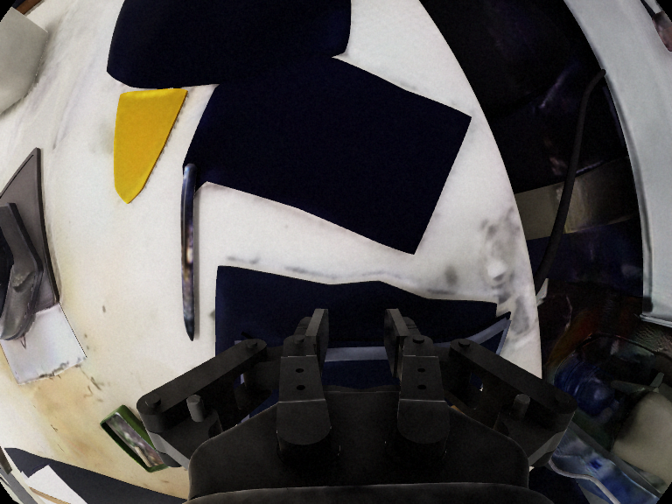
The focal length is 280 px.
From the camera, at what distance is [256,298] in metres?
0.20

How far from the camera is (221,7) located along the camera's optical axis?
149 mm

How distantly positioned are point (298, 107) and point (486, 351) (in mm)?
191

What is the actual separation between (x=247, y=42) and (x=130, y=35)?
0.12 m

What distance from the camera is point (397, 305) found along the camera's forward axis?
0.21 meters

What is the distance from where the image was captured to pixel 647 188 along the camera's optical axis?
329 millimetres

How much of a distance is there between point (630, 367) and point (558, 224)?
1.58 m

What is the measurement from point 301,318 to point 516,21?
2.800 feet

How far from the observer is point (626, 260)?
48.8 cm

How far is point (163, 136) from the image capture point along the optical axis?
18.0 cm

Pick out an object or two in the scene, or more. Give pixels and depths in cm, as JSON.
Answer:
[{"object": "dark flat sheet", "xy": [265, 130], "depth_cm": 18.5}, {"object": "small green tray", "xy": [125, 410], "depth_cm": 20.3}, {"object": "dark pen", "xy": [188, 198], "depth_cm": 18.1}]

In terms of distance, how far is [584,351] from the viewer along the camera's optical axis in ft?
3.71

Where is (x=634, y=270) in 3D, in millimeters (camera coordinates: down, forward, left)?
(53, 465, -841)

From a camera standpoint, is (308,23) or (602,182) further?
(602,182)

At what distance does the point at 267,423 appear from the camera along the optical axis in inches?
2.46

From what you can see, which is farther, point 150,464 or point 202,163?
point 150,464

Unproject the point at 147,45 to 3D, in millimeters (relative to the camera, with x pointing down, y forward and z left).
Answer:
(-171, 150, 156)
